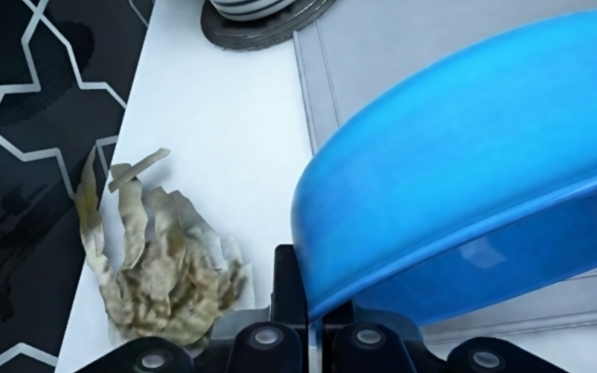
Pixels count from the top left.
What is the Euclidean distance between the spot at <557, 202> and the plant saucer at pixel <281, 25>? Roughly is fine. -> around 37 cm
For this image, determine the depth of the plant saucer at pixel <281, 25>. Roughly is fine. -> around 41 cm
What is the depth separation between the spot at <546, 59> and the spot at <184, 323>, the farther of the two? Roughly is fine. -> around 17 cm
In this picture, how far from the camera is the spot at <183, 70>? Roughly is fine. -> around 45 cm
